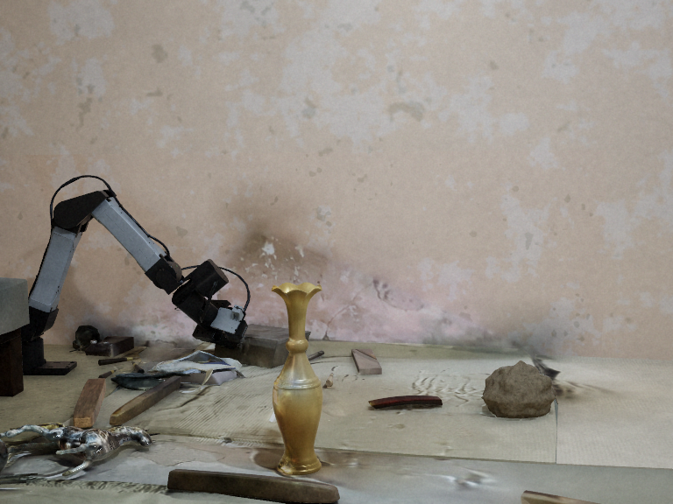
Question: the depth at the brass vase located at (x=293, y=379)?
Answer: Maybe 139 centimetres.

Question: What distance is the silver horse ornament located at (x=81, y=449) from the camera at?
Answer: 141 centimetres, roughly.

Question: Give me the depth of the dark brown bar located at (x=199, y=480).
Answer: Approximately 131 centimetres.

